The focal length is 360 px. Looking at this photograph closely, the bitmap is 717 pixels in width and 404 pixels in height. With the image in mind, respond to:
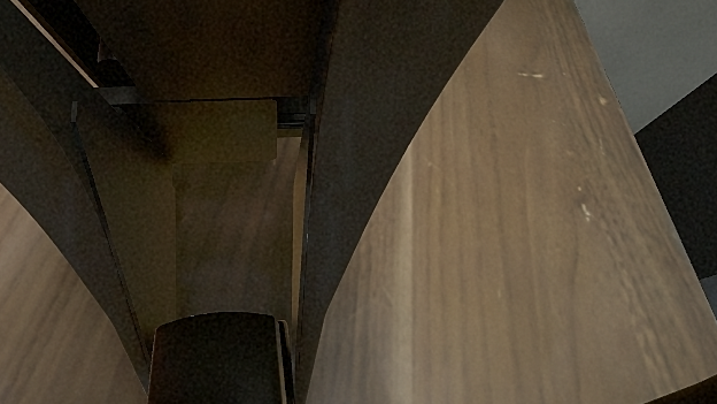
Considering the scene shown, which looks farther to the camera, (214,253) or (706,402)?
(214,253)

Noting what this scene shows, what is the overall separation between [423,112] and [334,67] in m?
0.019

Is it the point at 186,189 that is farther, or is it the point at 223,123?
the point at 186,189

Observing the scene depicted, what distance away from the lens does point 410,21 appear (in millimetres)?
46

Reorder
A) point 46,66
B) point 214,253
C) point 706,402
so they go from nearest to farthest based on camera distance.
point 706,402 < point 46,66 < point 214,253

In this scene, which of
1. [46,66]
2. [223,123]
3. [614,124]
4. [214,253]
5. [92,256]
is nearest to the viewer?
[46,66]

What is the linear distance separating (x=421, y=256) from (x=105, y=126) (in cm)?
12.3

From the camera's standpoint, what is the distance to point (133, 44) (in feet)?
0.187

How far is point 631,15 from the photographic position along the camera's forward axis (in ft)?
2.518

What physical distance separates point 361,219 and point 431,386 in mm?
81

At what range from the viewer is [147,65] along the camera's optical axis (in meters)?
0.064

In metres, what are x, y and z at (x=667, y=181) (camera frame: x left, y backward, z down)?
(-0.244, -0.382, -0.023)

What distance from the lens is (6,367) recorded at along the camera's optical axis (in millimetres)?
99

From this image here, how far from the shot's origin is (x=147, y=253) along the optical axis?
0.090 m

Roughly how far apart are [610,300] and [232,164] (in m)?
0.156

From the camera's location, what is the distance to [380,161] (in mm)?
70

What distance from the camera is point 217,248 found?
136mm

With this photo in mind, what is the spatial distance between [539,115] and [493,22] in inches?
3.09

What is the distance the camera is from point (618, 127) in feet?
0.710

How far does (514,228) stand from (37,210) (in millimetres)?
168

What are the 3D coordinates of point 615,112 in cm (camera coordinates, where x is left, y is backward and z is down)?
(-12.4, -22.2, -4.9)

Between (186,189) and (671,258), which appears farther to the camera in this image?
(671,258)

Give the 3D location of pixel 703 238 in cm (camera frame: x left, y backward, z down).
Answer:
(-24.3, -35.0, 2.2)
